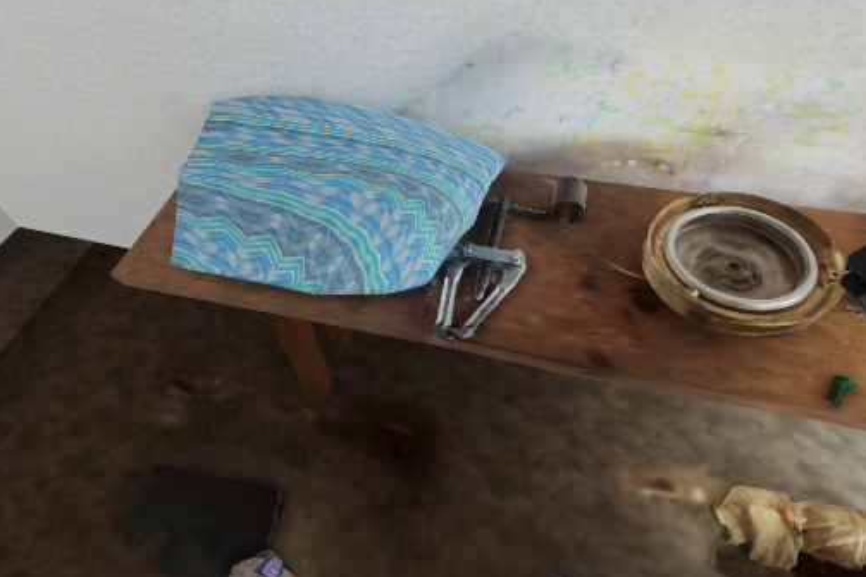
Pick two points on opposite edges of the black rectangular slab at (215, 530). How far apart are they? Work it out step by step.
Physical size ≈ 20.2 cm
Endpoints: (175, 521), (268, 543)
Size in pixels = √((268 − 175)² + (543 − 521)²) = 96 px
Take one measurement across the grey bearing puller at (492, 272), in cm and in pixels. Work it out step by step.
Physical size ≈ 9.3 cm
Endpoints: (458, 249), (512, 287)
Size in pixels = √((512 − 458)² + (287 − 249)²) = 66 px
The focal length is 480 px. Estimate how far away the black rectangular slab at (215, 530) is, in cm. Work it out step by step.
Depth = focal length × physical size ÷ size in pixels = 480 × 20.2 ÷ 96 = 101.0 cm
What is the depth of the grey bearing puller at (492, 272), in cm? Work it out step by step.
Depth = focal length × physical size ÷ size in pixels = 480 × 9.3 ÷ 66 = 67.6 cm
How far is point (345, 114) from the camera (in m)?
0.76
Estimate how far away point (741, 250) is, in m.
0.61
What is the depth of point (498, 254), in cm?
63.0
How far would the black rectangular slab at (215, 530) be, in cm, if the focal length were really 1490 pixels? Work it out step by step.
Depth = focal length × physical size ÷ size in pixels = 1490 × 20.2 ÷ 96 = 313.5 cm
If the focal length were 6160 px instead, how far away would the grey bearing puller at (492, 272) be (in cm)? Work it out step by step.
Depth = focal length × physical size ÷ size in pixels = 6160 × 9.3 ÷ 66 = 868.0 cm
